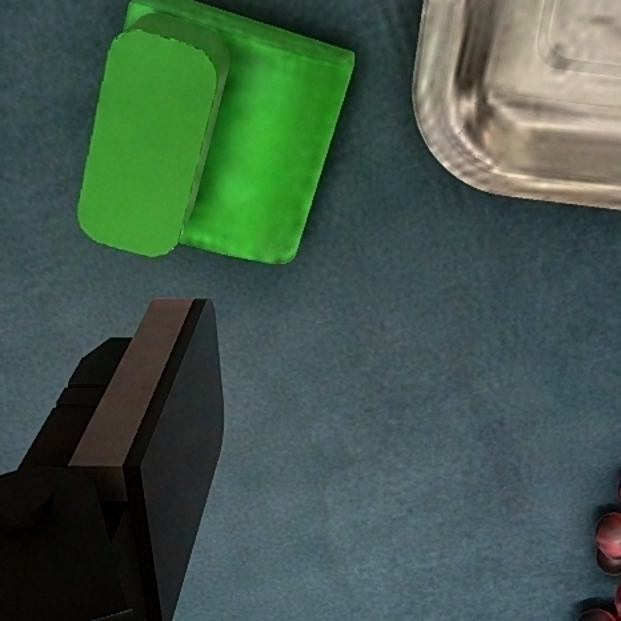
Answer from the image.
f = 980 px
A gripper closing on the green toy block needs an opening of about 0.068 meters.
